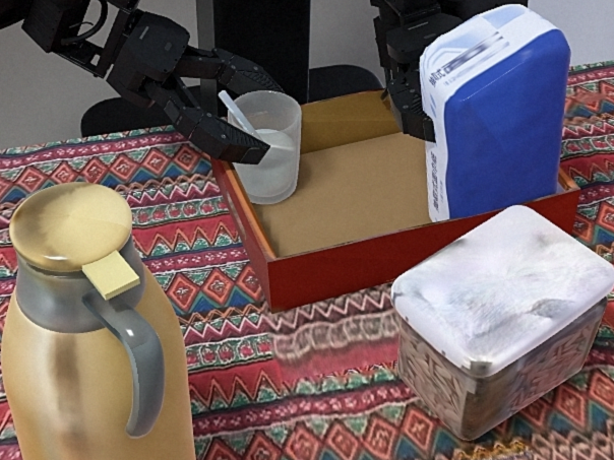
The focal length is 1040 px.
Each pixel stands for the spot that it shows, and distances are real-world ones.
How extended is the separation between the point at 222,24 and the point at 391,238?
0.66 meters

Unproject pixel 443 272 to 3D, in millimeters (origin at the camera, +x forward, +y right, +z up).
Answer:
(877, 113, -35)

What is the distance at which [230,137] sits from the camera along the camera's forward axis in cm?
101.4

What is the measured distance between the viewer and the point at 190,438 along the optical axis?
80.6cm

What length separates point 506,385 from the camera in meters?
0.85

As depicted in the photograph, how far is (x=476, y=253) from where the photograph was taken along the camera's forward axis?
89.5 centimetres

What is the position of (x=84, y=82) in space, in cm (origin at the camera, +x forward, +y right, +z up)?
(251.6, -54.5, 36.2)

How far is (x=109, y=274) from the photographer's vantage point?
62.9 cm

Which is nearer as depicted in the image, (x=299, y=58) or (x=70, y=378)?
(x=70, y=378)

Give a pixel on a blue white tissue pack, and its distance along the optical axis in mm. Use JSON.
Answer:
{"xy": [505, 57], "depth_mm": 902}

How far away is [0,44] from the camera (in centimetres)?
263.4

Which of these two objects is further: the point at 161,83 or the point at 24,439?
the point at 161,83

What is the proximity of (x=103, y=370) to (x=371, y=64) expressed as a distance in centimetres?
199.8

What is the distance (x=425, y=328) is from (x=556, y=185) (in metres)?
0.27

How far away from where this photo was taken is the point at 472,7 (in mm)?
1123

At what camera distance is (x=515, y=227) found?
920 mm

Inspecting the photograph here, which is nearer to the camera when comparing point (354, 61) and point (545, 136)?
point (545, 136)

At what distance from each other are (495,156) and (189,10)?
1.94 meters
